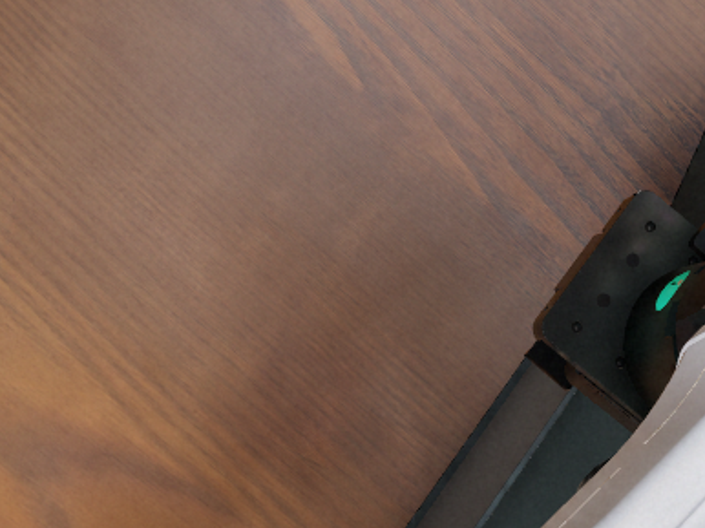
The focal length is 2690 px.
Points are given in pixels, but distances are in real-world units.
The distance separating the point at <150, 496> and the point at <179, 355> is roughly 6.0cm.
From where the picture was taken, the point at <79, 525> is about 109.2cm away.
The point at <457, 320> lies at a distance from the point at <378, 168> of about 7.4cm.
